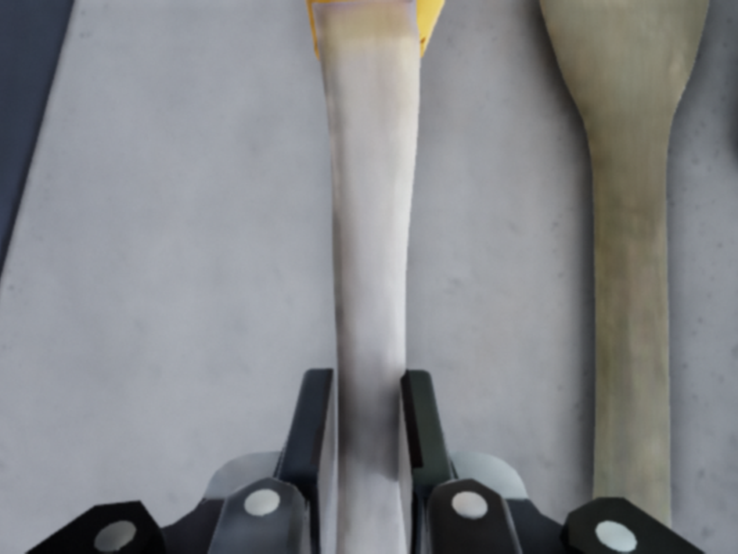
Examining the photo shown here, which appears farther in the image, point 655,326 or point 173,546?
point 655,326

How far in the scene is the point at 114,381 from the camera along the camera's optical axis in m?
0.158

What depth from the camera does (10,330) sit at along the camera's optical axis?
158 millimetres

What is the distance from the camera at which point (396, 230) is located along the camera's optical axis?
0.105 m

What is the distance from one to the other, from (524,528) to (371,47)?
9.3 centimetres

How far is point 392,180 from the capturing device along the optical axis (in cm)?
10.4

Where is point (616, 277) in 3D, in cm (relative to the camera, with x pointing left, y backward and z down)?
(-7.2, -14.3, 0.0)

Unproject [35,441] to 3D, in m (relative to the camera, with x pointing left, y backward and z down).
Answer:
(0.107, -0.158, 0.052)

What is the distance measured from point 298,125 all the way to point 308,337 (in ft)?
0.221

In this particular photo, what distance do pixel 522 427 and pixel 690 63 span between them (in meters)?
0.120

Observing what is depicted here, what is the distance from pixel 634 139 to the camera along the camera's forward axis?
14.3cm

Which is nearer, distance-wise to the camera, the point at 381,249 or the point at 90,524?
the point at 90,524

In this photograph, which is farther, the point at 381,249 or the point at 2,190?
the point at 2,190

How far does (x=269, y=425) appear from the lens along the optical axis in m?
0.158

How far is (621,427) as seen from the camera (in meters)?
0.143

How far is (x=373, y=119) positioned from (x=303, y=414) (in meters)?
0.061

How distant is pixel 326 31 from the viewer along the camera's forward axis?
0.339ft

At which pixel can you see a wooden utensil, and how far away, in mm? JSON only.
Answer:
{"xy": [636, 56], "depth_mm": 144}
